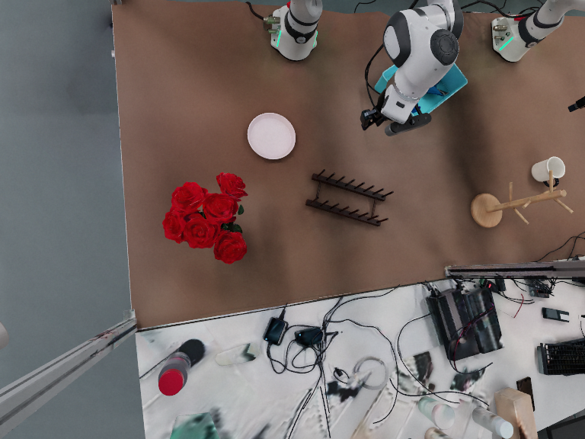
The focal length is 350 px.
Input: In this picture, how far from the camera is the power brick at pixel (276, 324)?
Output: Roughly 1.20 m from the viewpoint.
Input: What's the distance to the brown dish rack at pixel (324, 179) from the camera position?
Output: It's roughly 1.33 m from the lens.
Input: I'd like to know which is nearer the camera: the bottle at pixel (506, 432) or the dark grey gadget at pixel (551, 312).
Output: The bottle sits closer.
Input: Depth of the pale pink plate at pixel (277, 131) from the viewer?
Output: Estimated at 1.34 m.
